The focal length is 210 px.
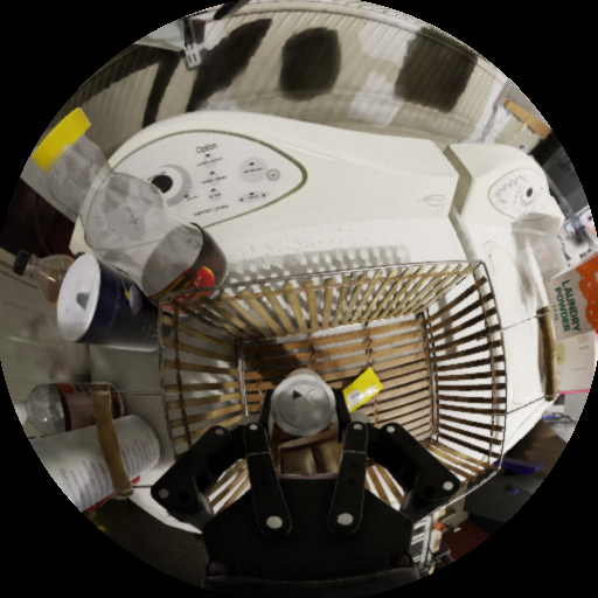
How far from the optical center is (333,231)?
0.279 meters

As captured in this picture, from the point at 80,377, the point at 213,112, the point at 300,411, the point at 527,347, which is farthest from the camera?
the point at 80,377

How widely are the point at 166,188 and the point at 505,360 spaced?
434 mm

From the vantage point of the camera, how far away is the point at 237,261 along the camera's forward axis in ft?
0.878

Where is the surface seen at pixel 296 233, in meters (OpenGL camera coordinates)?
(-0.004, 0.090, -0.278)

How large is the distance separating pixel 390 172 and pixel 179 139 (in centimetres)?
26.7

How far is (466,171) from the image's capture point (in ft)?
0.772

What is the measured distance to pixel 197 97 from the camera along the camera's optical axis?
262 millimetres

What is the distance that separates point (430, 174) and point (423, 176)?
1.5 centimetres

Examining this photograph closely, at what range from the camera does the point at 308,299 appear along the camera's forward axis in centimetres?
18.2

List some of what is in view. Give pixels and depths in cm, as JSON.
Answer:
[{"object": "clear bottle", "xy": [144, 224], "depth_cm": 10.7}, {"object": "yellow packet", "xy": [362, 387], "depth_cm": 21.5}, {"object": "white laundry machine", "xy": [514, 298], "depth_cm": 24.8}, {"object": "slatted basket", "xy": [112, 439], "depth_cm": 9.4}, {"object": "small container", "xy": [292, 407], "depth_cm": 12.2}]

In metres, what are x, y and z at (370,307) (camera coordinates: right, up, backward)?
(0.076, -0.009, -0.214)

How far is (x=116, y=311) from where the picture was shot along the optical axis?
140 mm

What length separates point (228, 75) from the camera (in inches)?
9.17

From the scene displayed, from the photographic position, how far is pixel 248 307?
0.252m

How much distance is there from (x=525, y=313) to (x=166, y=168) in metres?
0.632

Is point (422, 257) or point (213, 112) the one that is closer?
point (213, 112)

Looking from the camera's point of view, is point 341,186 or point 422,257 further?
point 422,257
